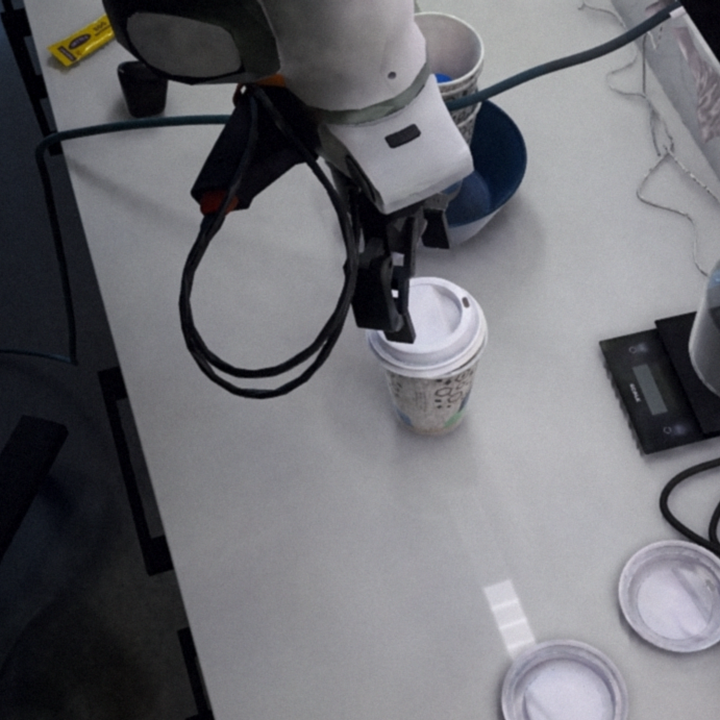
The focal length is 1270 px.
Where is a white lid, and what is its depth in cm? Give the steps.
Pixel: (656, 595)
Opposite edges: (639, 635), (717, 557)
Apparent size = √((717 − 639)² + (635 − 557)²) = 110 px
Physical size ≈ 9.0 cm
Depth = focal length × physical size ÷ apparent size = 1270 × 9.0 ÷ 110 = 103.9 cm
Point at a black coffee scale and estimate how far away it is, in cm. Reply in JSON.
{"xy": [685, 414], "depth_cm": 107.9}
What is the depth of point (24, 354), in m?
2.118
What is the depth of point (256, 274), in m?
1.149
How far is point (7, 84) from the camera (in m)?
2.472
